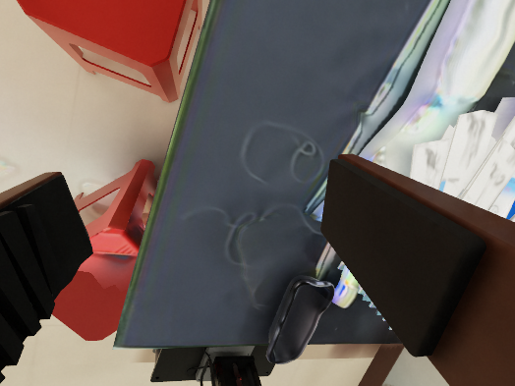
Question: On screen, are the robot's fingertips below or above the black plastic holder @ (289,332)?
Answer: above

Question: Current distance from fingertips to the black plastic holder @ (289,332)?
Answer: 290 mm

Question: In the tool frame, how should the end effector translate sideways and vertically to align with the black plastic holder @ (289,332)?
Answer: right: 89 mm and down: 252 mm

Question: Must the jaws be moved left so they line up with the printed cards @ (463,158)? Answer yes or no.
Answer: no

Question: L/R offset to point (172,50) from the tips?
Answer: left: 80 mm

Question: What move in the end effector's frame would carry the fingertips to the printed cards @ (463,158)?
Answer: right: 244 mm, down: 32 mm and forward: 127 mm

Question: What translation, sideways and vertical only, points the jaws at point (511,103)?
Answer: right: 332 mm and up: 16 mm

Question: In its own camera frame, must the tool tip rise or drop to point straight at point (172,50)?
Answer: up

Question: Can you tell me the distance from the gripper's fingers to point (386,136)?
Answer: 224 mm

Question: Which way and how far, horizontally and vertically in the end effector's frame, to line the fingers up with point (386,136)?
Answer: right: 172 mm and down: 12 mm

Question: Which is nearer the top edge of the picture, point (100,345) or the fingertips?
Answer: the fingertips

